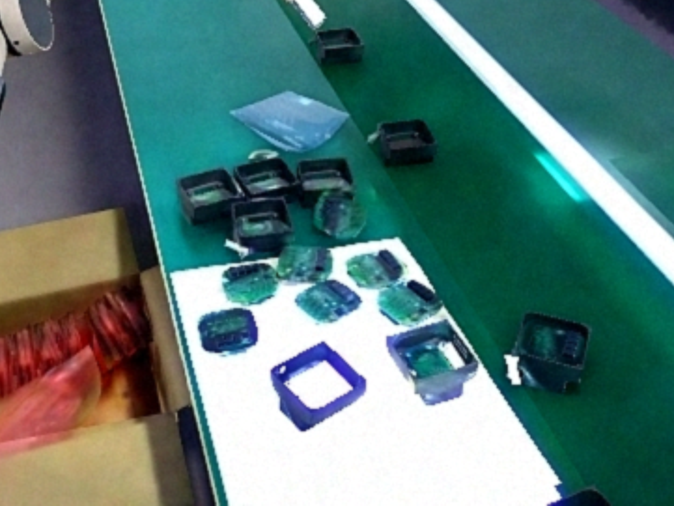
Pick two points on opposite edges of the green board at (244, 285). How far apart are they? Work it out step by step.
Actual span ~ 8.0 cm
Edge pixels: (224, 289), (277, 280)
Span in pixels = sqrt((277 - 224)**2 + (289 - 280)**2) = 54 px
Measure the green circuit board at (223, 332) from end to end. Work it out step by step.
Actual span ~ 8.1 cm
Edge pixels: (199, 337), (257, 327)
Span in pixels = sqrt((257 - 199)**2 + (337 - 327)**2) = 59 px
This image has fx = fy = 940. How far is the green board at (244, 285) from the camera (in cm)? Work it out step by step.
Distance from the camera = focal length * actual span / span in pixels = 940 * 8.0 / 54 = 139.3 cm
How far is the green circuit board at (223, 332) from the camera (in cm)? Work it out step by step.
Distance from the camera = focal length * actual span / span in pixels = 940 * 8.1 / 59 = 129.1 cm
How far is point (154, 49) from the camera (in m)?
2.099
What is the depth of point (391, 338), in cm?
124.0
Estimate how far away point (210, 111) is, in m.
1.863
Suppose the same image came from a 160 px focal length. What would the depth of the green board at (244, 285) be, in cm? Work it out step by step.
Distance from the camera = focal length * actual span / span in pixels = 160 * 8.0 / 54 = 23.7 cm
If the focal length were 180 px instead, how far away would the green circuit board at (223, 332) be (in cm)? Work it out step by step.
Distance from the camera = focal length * actual span / span in pixels = 180 * 8.1 / 59 = 24.7 cm
